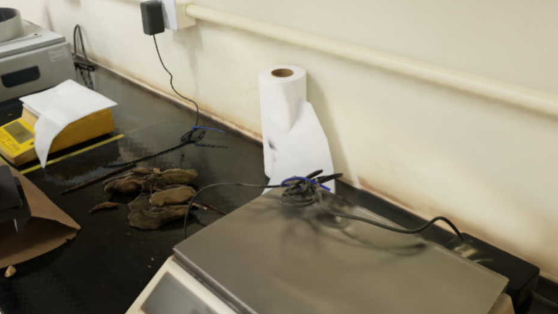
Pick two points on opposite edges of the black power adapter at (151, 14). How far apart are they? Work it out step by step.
Physical size ≈ 6.8 cm
Opposite edges: (150, 0), (154, 34)
Size in pixels = √((154 − 150)² + (34 − 0)²) = 34 px
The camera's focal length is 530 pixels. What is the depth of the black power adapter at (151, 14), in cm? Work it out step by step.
Depth = focal length × physical size / size in pixels = 530 × 6.8 / 34 = 106.0 cm
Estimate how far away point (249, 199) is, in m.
0.93
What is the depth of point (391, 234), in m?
0.66
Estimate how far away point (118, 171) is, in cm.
104.0
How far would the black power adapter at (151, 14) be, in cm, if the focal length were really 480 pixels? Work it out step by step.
Depth = focal length × physical size / size in pixels = 480 × 6.8 / 34 = 96.0 cm
